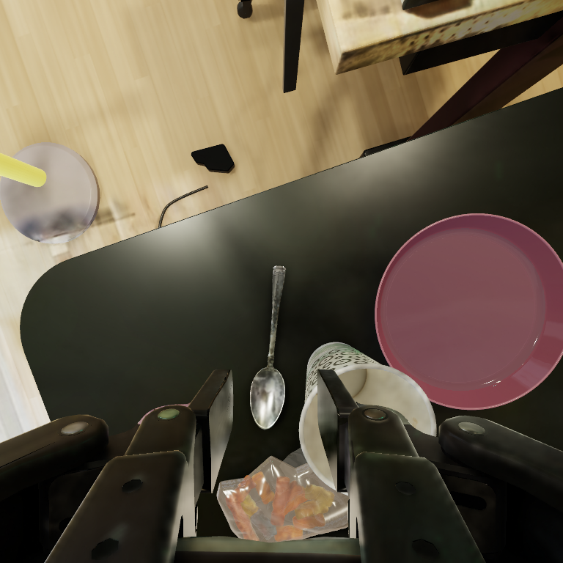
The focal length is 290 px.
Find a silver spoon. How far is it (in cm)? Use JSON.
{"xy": [267, 415], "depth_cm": 29.5}
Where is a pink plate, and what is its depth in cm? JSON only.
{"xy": [471, 322], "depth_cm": 29.5}
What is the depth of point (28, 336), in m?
0.31
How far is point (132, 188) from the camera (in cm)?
102.2
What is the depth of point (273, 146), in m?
1.01
